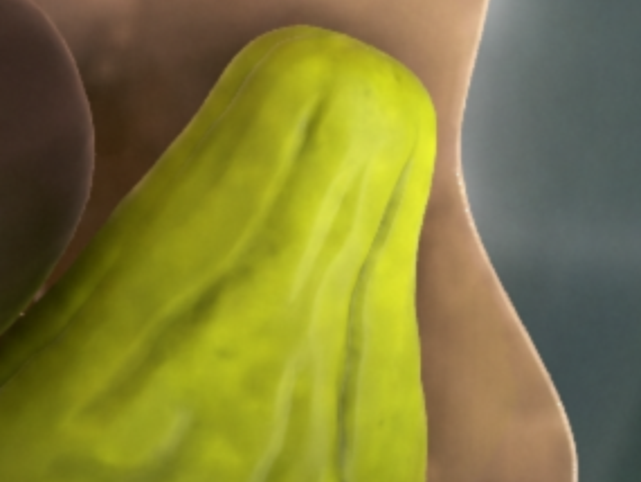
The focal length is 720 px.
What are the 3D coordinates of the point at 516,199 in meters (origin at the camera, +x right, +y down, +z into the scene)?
(0.044, -0.009, 0.158)

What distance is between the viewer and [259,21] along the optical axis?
93 mm

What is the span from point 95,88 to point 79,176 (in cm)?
3.0

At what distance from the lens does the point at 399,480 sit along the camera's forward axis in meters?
0.086

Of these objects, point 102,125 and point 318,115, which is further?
point 102,125

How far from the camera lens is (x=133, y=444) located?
0.241ft

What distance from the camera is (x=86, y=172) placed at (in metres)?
0.091

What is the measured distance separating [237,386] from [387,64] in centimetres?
3.9

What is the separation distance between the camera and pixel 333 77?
74 mm

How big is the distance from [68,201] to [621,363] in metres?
0.155

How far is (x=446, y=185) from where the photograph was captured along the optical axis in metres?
0.100

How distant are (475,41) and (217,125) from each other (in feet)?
0.105

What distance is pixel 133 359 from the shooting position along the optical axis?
0.076m

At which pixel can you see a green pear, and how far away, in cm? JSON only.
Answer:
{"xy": [226, 327], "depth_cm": 7.5}

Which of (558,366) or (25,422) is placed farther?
(558,366)

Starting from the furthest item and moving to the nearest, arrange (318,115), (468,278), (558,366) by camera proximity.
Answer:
(558,366), (468,278), (318,115)

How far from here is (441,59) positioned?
0.085 m

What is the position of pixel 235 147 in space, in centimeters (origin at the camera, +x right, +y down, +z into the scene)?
(-0.9, -1.0, 7.6)
